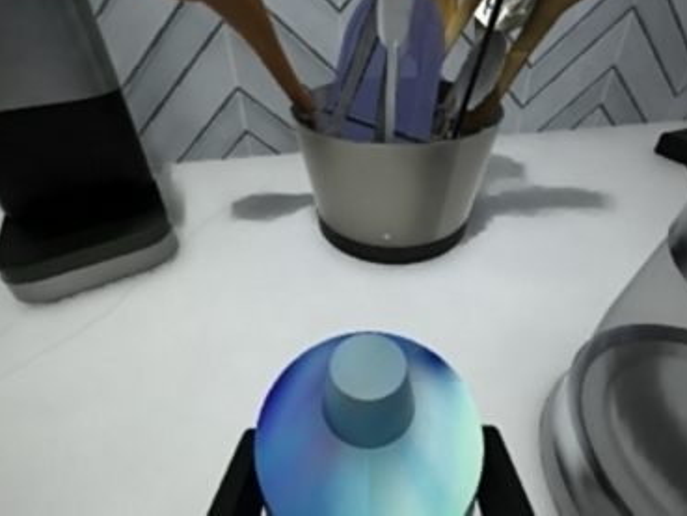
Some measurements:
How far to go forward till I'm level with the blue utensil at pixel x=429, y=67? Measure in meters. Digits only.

0.225

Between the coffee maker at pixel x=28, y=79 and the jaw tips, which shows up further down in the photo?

the jaw tips

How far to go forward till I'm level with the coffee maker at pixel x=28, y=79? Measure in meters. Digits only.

0.170

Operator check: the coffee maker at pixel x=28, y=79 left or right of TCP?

left

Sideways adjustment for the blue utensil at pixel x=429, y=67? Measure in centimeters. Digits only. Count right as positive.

+4.8

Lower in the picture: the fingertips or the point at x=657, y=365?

the fingertips

